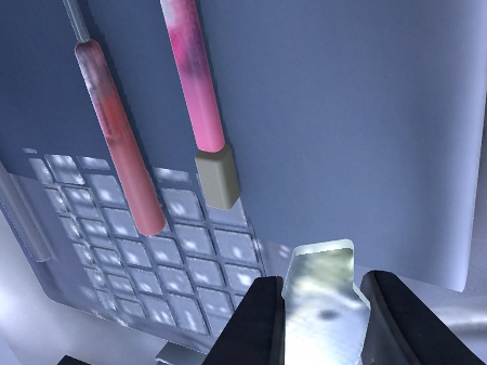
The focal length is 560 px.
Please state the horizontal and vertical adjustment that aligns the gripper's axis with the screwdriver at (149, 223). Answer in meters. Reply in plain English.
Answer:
The gripper should go 0.059 m to the left and 0.059 m down.
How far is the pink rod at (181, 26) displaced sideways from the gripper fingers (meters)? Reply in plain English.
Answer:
Should be 0.035 m to the left.
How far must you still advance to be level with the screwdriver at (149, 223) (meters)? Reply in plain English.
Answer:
About 0.108 m, forward only.
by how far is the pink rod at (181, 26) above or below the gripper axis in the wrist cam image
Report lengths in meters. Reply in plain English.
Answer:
0.026 m up.
